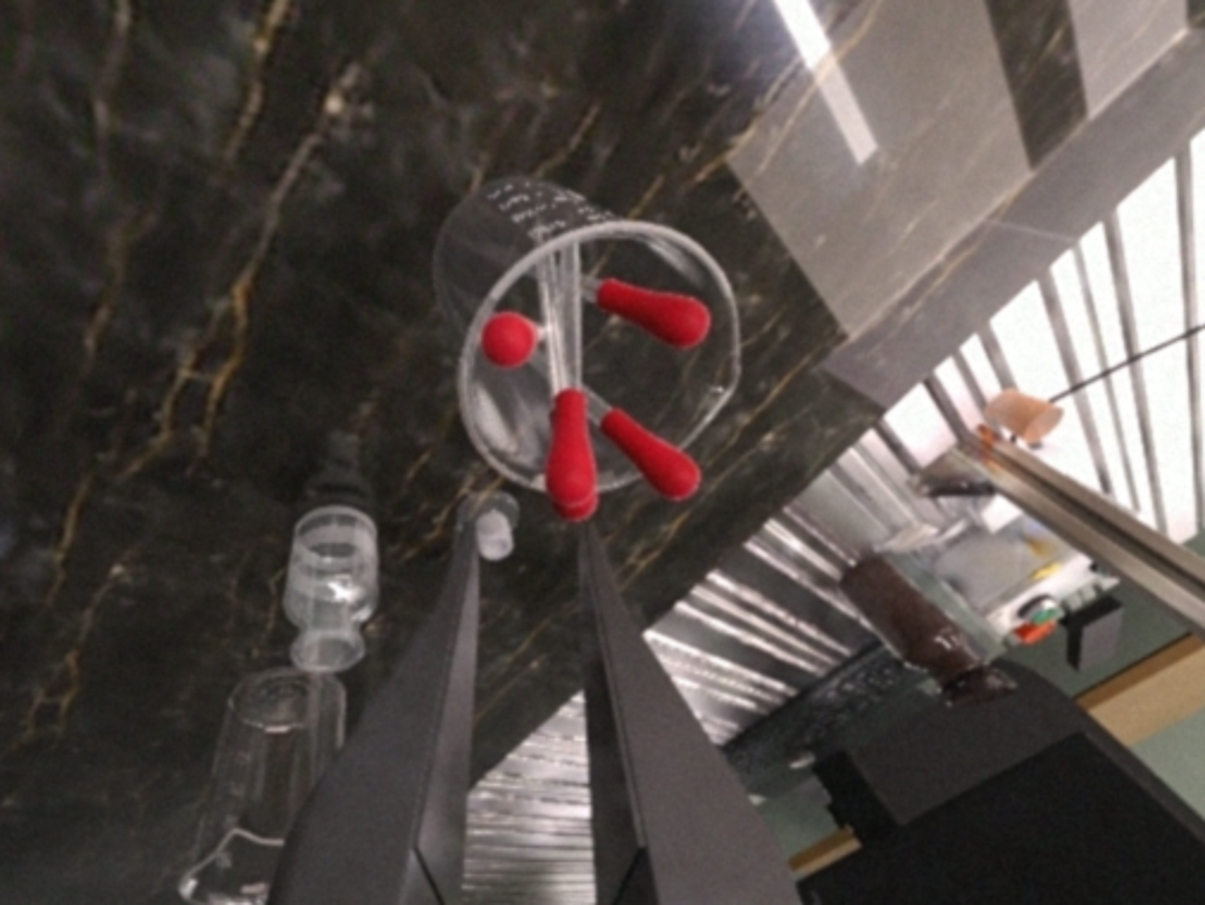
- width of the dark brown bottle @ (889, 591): 0.050 m.
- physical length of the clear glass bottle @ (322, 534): 0.085 m.
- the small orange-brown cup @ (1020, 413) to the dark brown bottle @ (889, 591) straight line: 0.165 m.
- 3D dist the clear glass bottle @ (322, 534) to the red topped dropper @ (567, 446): 0.174 m.
